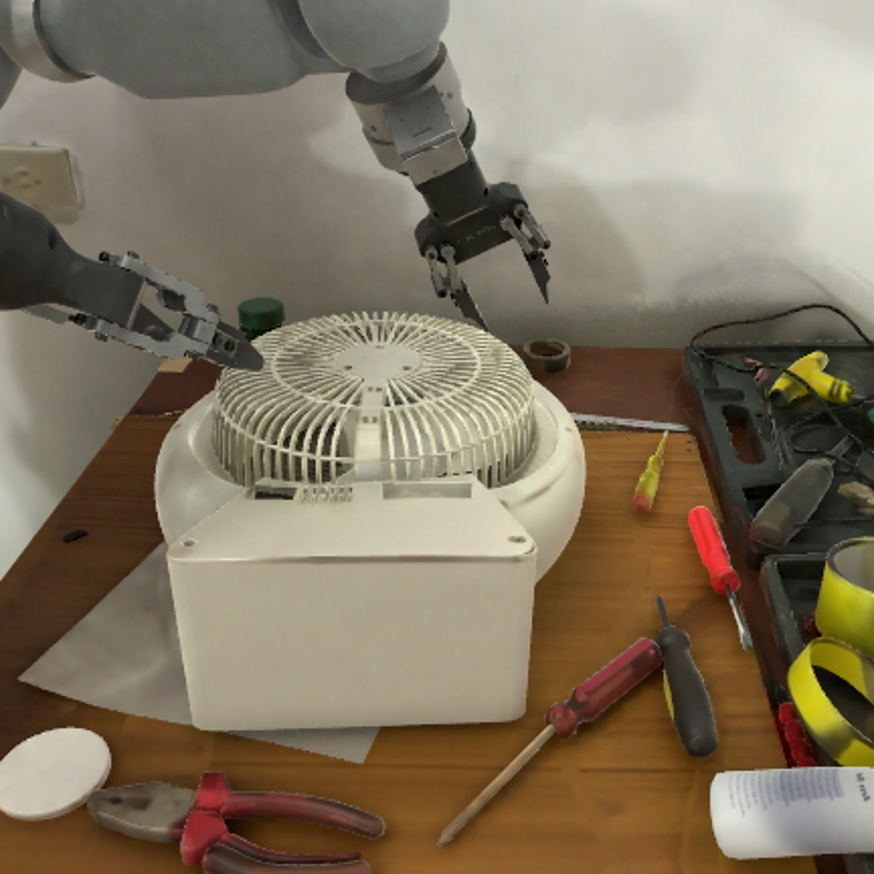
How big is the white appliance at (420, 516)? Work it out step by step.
Actual size ≈ 25.6 cm
Edges: (159, 525), (580, 512)
Apparent size = √((580 - 159)² + (525 - 512)²) = 421 px
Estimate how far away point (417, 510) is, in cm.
51.7
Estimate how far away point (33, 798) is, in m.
0.480
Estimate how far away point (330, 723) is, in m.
0.524
